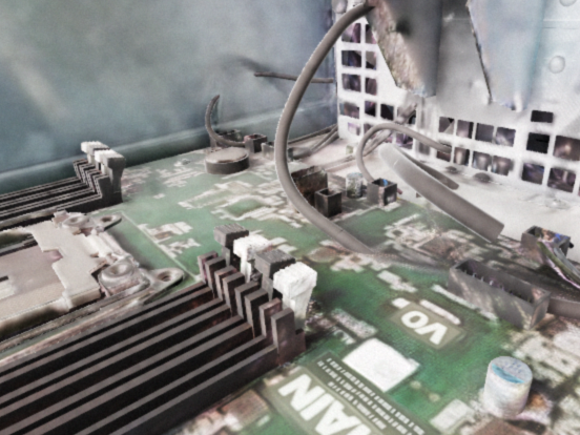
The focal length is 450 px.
<question>I'd like the distance from the camera to pixel 252,237.</question>
<answer>11.8 cm</answer>
<question>Please tell me the depth of pixel 325,207 as seen from the camera.</question>
<answer>16.8 cm</answer>
<question>Distance between pixel 577,264 and pixel 325,207 please</question>
<answer>8.3 cm</answer>
<question>What's the camera's distance to pixel 6,195?</question>
<answer>20.2 cm</answer>
<question>Tell me which of pixel 58,22 and pixel 407,230 sits nearer to the lens.</question>
<answer>pixel 407,230</answer>
<question>Who is nearer to the camera, pixel 130,8 or pixel 577,264?</question>
<answer>pixel 577,264</answer>
<question>So how far is pixel 130,8 from pixel 252,237?</question>
<answer>16.0 cm</answer>
